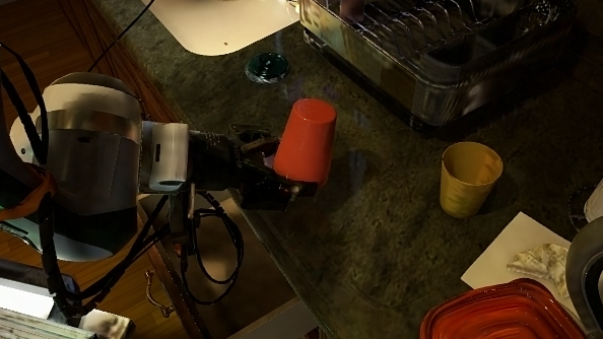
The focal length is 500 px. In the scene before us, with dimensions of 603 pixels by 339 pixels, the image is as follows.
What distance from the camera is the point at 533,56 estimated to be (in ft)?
2.462

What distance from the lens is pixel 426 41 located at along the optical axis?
0.896 meters

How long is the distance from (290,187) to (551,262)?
34.2 centimetres

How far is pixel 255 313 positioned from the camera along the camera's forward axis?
80.8cm

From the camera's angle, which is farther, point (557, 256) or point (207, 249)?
point (207, 249)

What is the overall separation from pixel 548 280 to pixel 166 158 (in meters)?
0.487

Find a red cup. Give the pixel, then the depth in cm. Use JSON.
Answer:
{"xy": [303, 151], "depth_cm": 61.5}

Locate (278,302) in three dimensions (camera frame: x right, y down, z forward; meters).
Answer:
(-0.038, 0.219, 0.817)

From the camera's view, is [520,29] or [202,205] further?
[202,205]

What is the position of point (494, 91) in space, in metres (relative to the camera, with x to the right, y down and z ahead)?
(0.294, -0.118, 0.753)

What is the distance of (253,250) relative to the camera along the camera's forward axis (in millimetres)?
888

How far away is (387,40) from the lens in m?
0.942

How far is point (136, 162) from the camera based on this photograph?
0.497 m

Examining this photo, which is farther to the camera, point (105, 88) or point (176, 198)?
point (176, 198)

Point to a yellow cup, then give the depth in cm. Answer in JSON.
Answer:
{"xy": [462, 184], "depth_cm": 62.7}

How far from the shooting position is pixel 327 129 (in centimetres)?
60.5

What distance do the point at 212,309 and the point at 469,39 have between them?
57.5 cm

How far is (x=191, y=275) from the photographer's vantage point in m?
0.860

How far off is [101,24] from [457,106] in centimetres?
108.9
